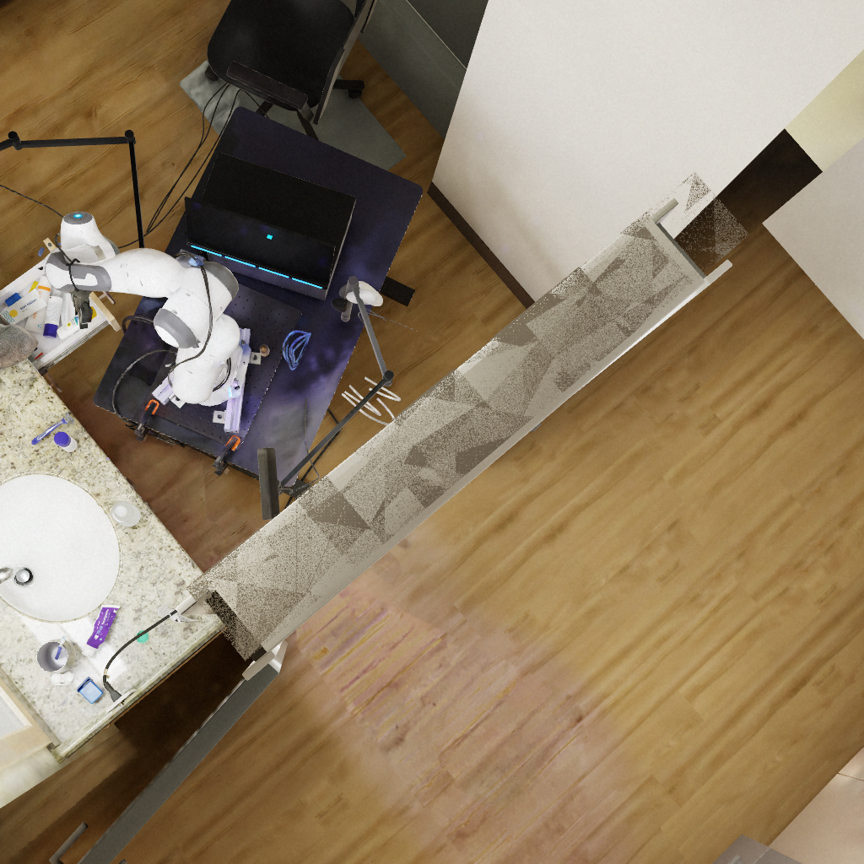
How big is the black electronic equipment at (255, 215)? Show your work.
Actual span ≈ 41.8 cm
Endpoints: (201, 198), (342, 243)
Apparent span = √((342 − 201)² + (243 − 198)²) = 148 px
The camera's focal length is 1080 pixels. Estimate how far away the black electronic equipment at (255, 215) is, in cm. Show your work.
Distance = focal length × actual span ÷ apparent span = 1080 × 41.8 ÷ 148 = 305.0 cm
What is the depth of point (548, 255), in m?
3.600
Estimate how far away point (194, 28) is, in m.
4.088
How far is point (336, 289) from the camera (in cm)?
325.0
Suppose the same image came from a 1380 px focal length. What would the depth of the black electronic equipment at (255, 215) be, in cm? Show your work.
Distance = focal length × actual span ÷ apparent span = 1380 × 41.8 ÷ 148 = 389.8 cm
